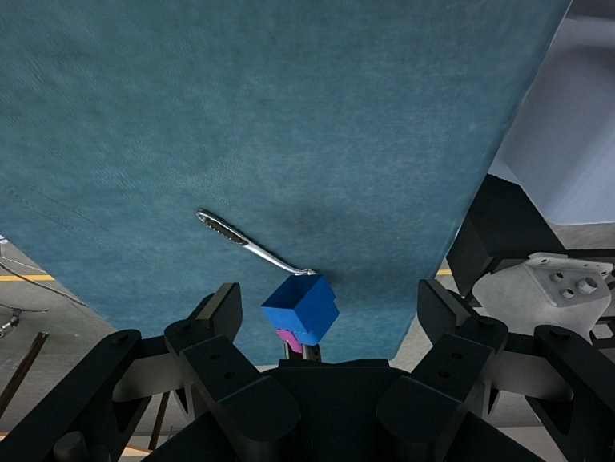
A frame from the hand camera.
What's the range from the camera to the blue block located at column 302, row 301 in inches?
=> ~13.4 inches.
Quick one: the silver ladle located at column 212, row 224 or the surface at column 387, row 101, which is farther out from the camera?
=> The silver ladle located at column 212, row 224.
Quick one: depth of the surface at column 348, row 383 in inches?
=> ~3.0 inches.
